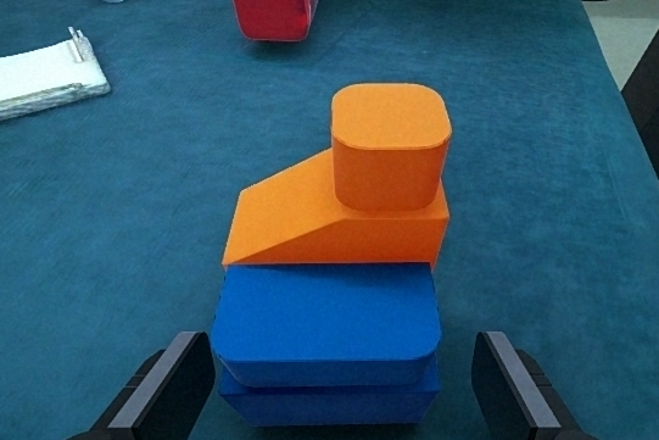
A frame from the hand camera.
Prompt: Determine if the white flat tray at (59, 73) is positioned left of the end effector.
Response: yes

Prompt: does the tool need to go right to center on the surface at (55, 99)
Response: no

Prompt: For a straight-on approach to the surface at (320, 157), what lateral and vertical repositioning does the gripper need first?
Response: 0.6 cm left and 5.9 cm up

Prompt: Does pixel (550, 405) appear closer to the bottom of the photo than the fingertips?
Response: yes

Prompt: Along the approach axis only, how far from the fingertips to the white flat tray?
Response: 21.0 cm

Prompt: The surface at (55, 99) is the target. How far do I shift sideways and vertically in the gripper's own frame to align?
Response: 21.3 cm left and 7.4 cm up

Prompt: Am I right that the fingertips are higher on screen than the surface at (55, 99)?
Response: no

